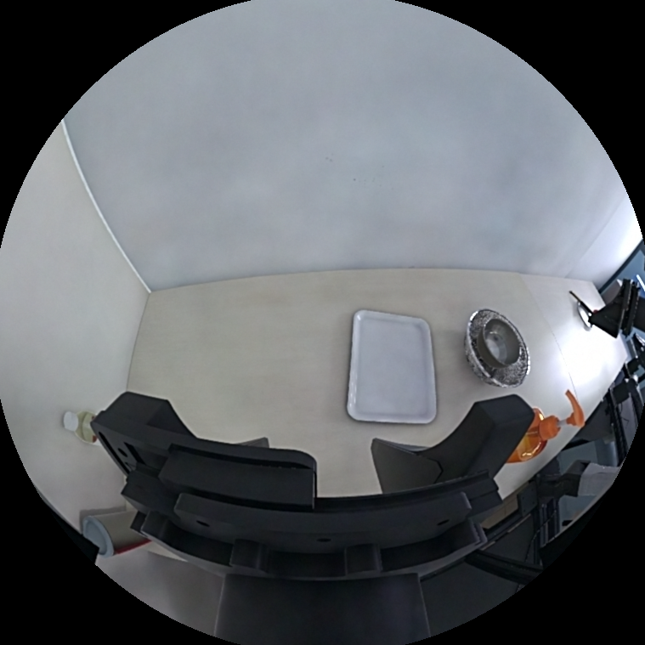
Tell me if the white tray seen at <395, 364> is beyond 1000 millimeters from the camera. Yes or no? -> no
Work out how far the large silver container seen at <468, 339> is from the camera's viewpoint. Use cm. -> Looks like 43.6 centimeters.
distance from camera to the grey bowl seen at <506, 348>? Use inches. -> 18.7 inches or so.
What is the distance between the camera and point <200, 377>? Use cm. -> I'd say 43.7 centimeters.
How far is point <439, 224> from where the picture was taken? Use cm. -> Its depth is about 51.0 centimeters.
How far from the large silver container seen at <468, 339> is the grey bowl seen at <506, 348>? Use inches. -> Around 7.0 inches, point to point.
